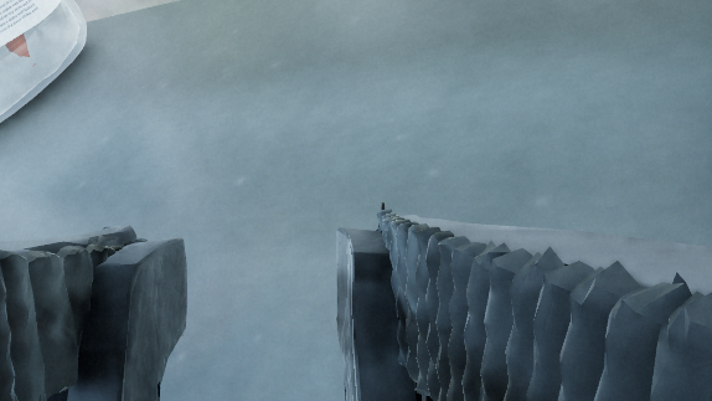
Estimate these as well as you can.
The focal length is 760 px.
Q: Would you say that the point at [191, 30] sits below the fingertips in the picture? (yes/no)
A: no
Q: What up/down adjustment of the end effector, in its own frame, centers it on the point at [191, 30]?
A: down 3.4 cm
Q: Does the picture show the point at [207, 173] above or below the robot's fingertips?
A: above
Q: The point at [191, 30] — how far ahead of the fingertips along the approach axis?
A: 39.1 cm
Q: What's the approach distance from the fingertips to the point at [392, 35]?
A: 27.1 cm
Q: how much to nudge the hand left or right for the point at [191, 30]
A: left 7.0 cm
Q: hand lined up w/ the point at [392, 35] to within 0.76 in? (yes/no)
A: no
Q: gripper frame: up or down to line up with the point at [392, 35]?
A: down
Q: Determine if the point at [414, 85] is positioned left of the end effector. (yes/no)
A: no
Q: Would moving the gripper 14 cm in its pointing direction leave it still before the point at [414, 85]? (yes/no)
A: yes
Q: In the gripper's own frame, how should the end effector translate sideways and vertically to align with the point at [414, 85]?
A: right 4.7 cm; down 2.9 cm
